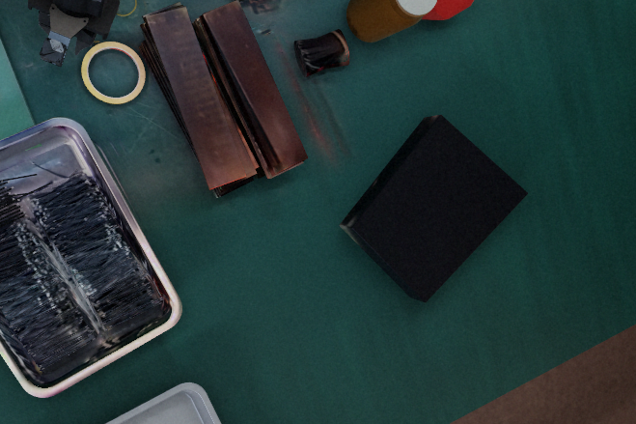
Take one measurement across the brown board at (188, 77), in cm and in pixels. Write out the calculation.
Actual size: about 26.9 cm
Edge pixels: (165, 11), (226, 183)
Size in the image = sqrt((226 - 165)^2 + (183 - 11)^2) = 182 px
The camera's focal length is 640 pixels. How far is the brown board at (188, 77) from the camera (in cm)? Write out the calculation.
Depth = focal length * actual size / size in the image = 640 * 26.9 / 182 = 94.6 cm
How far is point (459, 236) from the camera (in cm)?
120.8
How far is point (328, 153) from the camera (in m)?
1.16
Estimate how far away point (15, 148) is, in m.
0.94
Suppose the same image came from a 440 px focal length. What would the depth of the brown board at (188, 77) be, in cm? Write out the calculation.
Depth = focal length * actual size / size in the image = 440 * 26.9 / 182 = 65.0 cm
